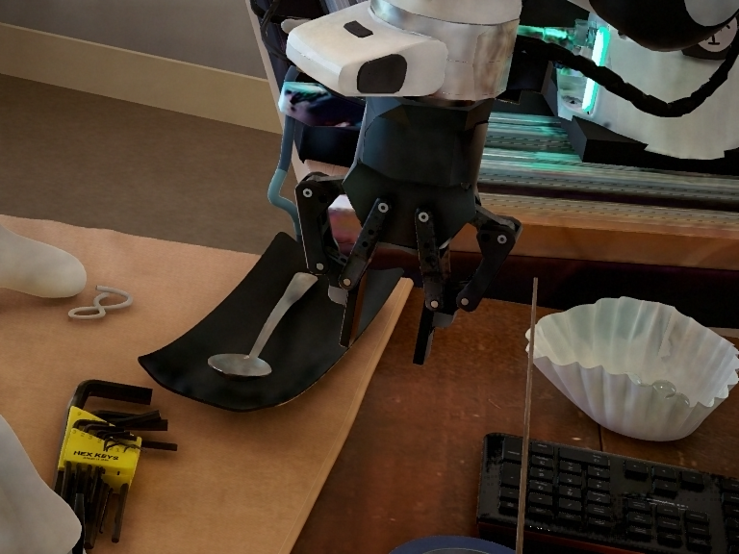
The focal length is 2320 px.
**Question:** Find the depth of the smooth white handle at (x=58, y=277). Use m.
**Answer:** 1.65 m

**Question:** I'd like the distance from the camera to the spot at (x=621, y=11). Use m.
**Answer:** 1.30 m

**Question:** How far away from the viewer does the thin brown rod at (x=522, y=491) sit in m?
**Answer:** 1.07 m

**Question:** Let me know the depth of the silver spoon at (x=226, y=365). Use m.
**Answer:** 1.58 m

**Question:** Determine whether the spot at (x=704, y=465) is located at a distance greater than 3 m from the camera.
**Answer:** No

